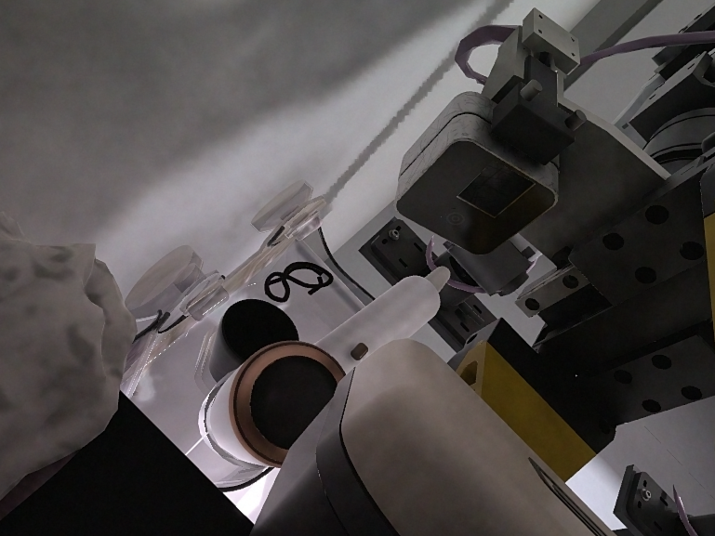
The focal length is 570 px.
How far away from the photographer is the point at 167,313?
33.6 cm

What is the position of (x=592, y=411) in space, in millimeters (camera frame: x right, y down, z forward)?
(90, 55, 219)

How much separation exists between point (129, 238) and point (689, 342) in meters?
0.232

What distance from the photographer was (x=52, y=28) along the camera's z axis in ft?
0.415

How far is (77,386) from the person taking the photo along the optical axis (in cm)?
8.6

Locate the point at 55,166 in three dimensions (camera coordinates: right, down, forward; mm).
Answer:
(-89, -30, 171)

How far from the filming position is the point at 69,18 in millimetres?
128

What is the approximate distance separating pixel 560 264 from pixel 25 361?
7.28 inches

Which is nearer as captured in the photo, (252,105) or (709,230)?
(709,230)

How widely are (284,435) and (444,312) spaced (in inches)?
16.55

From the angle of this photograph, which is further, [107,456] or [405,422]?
[107,456]

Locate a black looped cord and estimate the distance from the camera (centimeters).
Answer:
[267,283], 48.4 centimeters

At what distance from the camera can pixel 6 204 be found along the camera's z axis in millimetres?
167

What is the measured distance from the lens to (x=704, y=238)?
16.8 centimetres

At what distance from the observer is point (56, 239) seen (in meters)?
0.209

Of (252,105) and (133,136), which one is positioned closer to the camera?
(133,136)

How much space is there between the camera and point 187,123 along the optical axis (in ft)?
0.713
